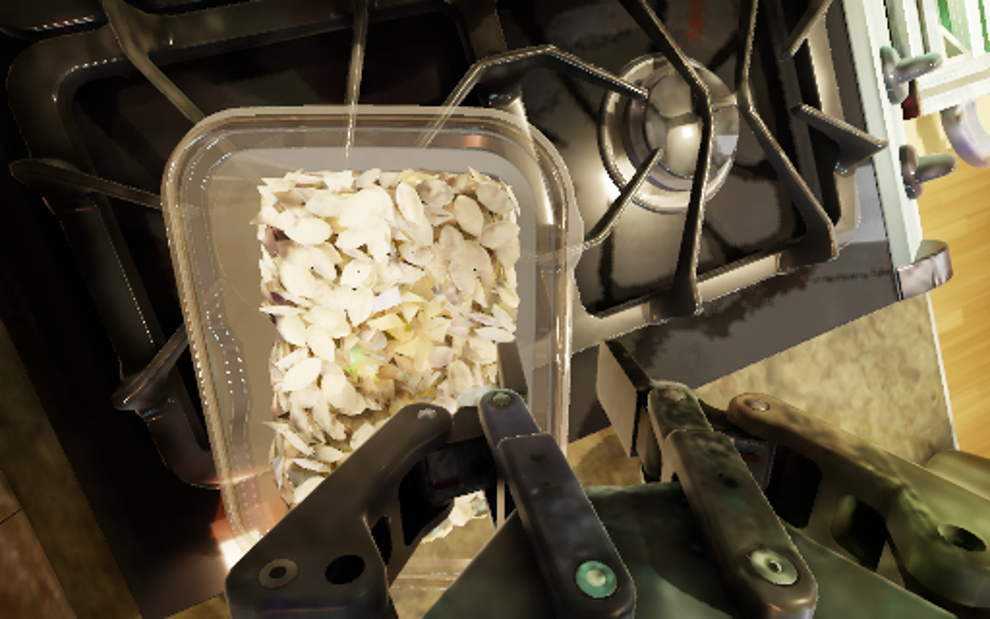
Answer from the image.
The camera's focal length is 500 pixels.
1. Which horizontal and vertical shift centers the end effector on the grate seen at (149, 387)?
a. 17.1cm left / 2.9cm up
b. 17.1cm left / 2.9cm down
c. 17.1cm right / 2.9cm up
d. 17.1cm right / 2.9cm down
b
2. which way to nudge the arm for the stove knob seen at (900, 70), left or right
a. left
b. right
b
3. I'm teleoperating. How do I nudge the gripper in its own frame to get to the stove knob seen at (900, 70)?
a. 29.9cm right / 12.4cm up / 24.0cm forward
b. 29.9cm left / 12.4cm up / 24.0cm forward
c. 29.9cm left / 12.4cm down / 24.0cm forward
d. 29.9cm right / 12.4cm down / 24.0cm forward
a
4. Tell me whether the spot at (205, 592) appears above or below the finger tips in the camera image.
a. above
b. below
b
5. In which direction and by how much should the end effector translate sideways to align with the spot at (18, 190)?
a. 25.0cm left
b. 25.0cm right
a
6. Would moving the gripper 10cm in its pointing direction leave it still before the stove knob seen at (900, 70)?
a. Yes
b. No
a
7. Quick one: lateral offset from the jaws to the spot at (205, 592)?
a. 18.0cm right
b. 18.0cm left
b
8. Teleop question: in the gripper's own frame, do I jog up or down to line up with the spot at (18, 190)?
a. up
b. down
a
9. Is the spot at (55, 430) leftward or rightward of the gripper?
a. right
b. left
b
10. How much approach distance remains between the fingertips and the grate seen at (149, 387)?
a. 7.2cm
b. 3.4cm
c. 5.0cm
c
